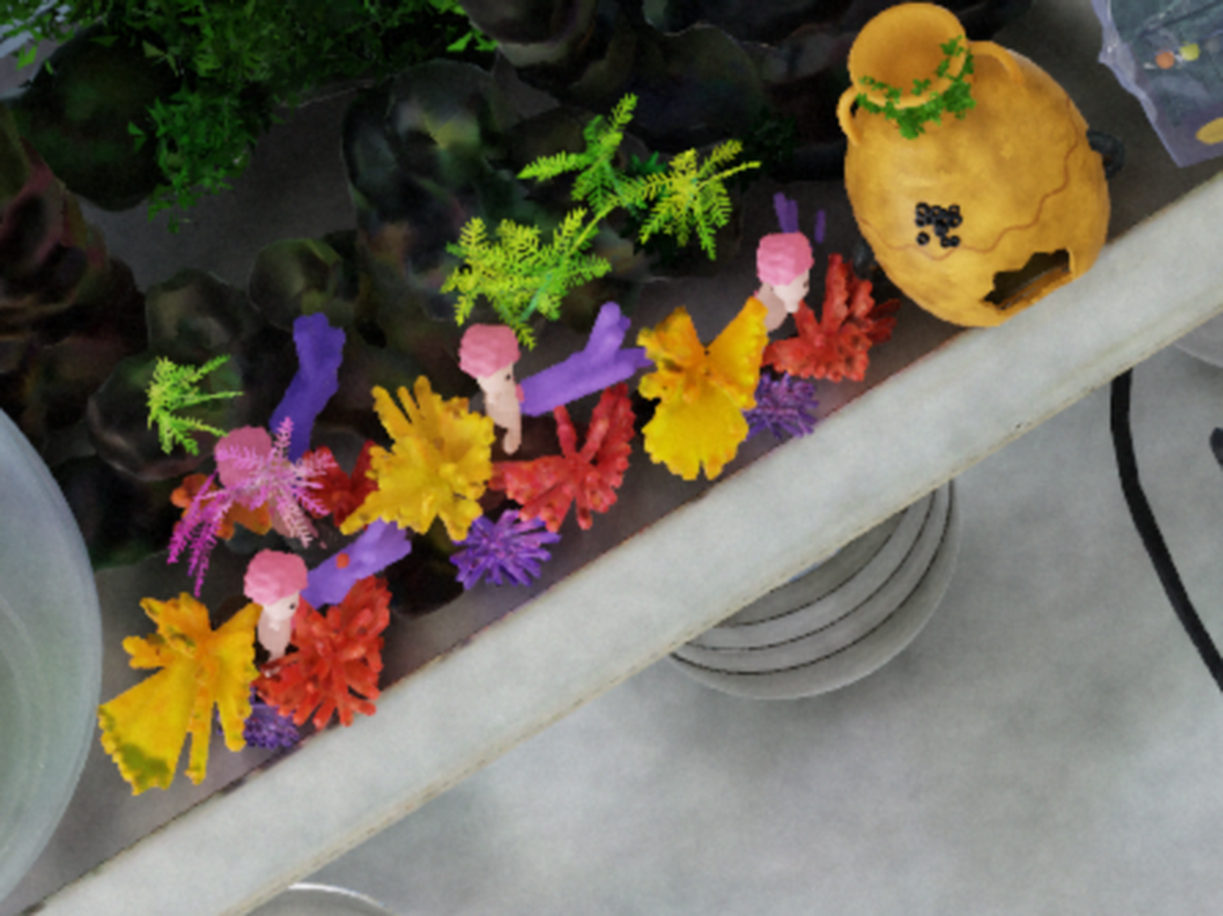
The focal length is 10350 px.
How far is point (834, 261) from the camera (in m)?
3.181
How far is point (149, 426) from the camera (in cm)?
315.2
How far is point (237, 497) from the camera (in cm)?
320.1
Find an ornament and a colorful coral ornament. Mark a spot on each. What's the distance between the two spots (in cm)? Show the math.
Ornament: pixel (289, 492), depth ≈ 317.4 cm
Colorful coral ornament: pixel (736, 385), depth ≈ 315.0 cm
Offset in the image plane ≈ 14.1 cm
Depth offset = 317.4 - 315.0 = 2.4 cm
Total distance = √(offset in the image plane² + depth offset²) = √(14.1² + 2.4²) = 14.3 cm
